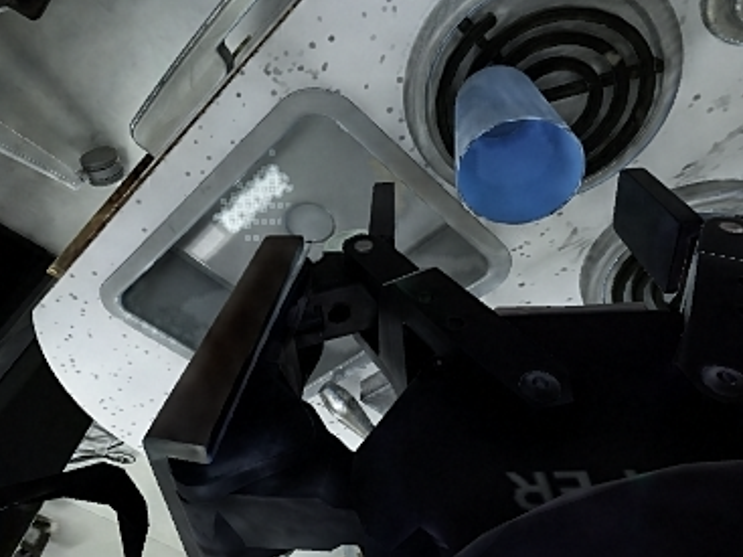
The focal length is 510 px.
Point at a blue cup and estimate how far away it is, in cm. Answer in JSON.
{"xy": [521, 167], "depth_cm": 23.3}
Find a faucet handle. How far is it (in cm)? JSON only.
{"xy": [341, 402], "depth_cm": 37.7}
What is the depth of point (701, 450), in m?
0.07
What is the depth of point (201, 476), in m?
0.07
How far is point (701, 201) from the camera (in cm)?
28.2
